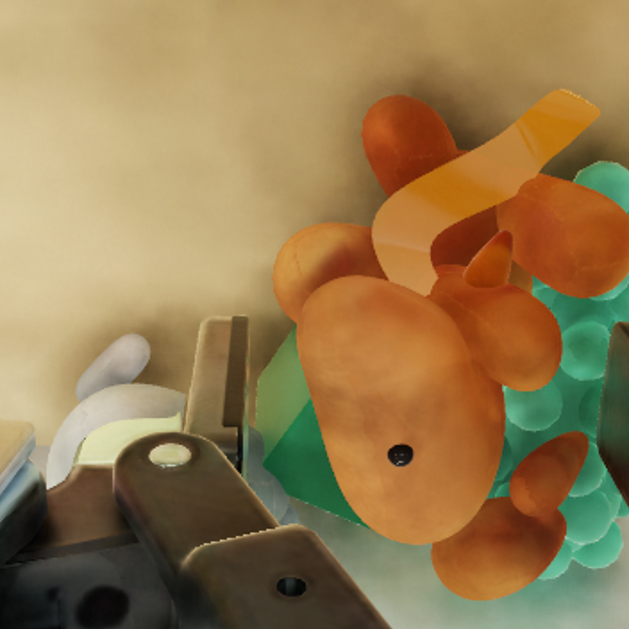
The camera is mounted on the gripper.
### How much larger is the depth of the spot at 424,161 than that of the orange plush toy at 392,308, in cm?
2.6

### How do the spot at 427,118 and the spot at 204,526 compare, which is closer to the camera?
spot at 204,526

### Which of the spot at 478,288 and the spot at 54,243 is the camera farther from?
spot at 54,243

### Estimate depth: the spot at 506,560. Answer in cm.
17.1

